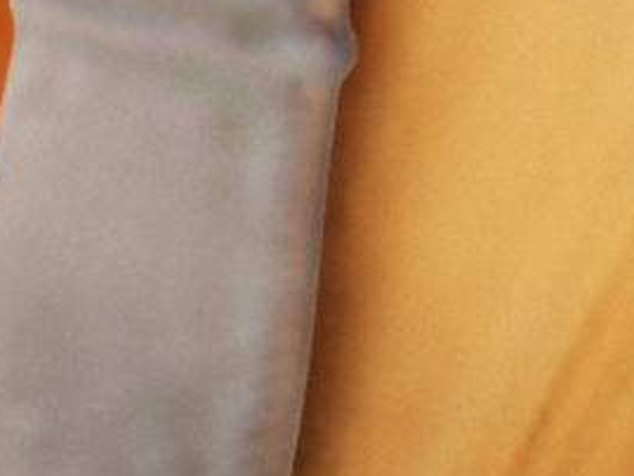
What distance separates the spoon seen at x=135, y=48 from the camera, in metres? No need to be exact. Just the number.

0.11

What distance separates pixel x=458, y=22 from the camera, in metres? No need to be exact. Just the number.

0.12

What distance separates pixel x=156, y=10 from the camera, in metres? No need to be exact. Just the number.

0.11

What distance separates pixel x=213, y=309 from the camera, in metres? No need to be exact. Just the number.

0.11

